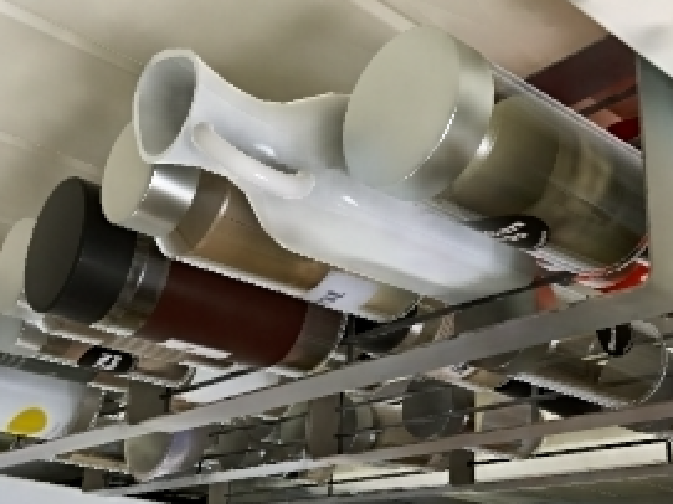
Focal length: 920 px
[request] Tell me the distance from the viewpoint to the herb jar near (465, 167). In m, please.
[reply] 0.234
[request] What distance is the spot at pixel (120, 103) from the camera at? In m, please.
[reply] 0.355
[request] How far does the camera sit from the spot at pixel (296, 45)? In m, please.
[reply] 0.316
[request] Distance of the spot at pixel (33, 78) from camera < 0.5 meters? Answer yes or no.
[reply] yes
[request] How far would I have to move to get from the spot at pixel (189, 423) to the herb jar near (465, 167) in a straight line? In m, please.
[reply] 0.275
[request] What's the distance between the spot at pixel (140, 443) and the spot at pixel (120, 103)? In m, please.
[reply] 0.409
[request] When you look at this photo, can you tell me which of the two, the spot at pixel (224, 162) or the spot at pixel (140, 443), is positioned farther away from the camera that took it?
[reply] spot at pixel (140, 443)
